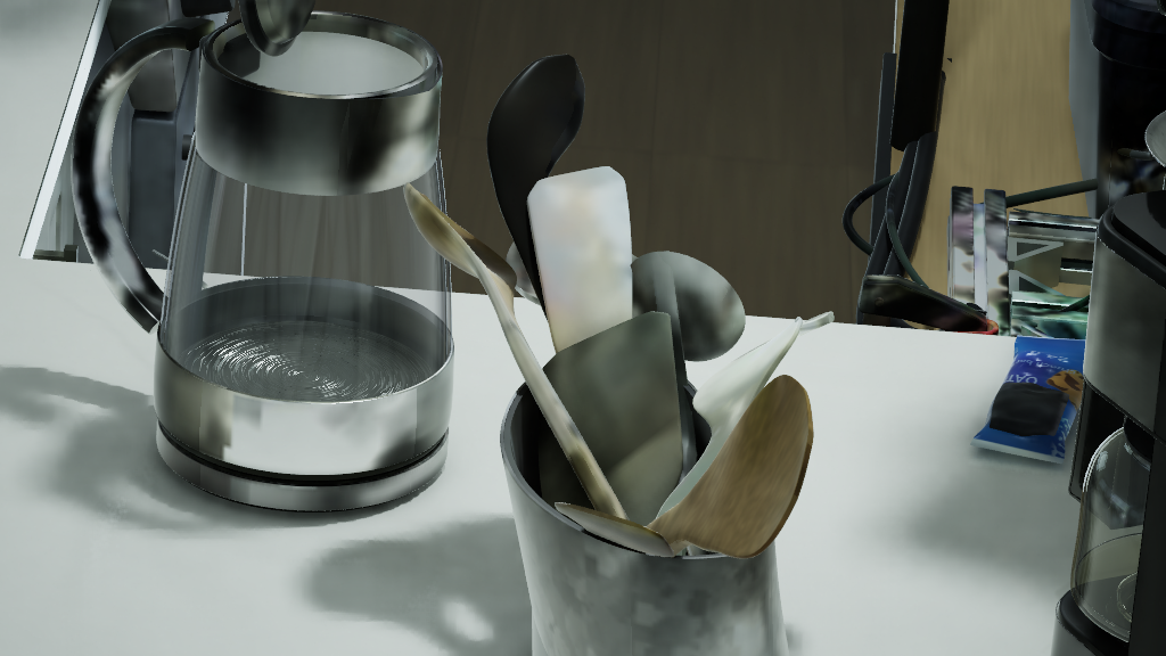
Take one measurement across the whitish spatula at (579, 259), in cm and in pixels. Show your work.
Actual size ≈ 4.7 cm
Opposite edges: (537, 267), (631, 250)
Size in pixels = √((631 - 537)² + (267 - 250)²) = 96 px
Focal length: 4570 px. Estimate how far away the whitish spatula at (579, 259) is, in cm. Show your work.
Distance from the camera = focal length · actual size / size in pixels = 4570 · 4.7 / 96 = 223.7 cm
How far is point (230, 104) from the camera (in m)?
2.281
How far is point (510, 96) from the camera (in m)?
2.261
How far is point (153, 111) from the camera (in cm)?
314.5
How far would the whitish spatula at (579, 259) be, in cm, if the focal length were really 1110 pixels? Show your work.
Distance from the camera = focal length · actual size / size in pixels = 1110 · 4.7 / 96 = 54.3 cm
